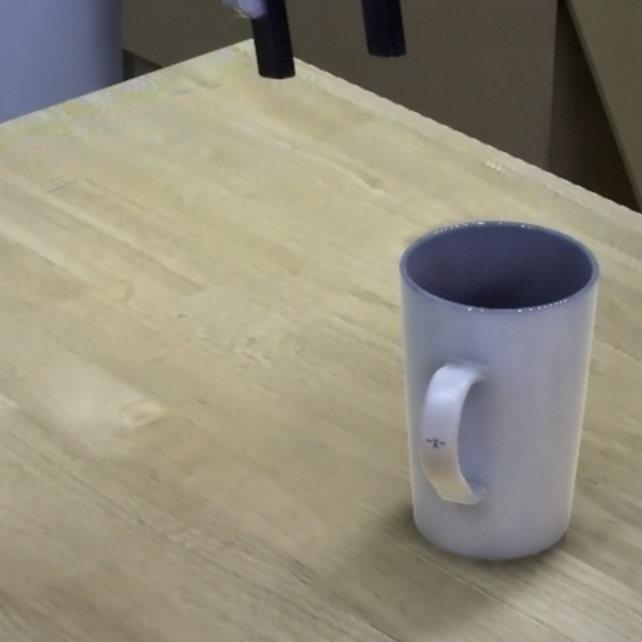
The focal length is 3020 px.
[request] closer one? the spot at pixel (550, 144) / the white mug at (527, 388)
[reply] the white mug at (527, 388)
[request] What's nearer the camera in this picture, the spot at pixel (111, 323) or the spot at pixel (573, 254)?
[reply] the spot at pixel (573, 254)
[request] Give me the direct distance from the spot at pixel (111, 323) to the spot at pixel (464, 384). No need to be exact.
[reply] around 0.3 metres
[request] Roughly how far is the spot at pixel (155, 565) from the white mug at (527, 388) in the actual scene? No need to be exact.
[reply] around 0.2 metres
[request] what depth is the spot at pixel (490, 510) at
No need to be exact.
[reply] around 1.3 metres
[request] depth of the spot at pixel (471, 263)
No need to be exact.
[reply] around 1.3 metres
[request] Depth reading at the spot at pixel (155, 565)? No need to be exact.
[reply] around 1.3 metres
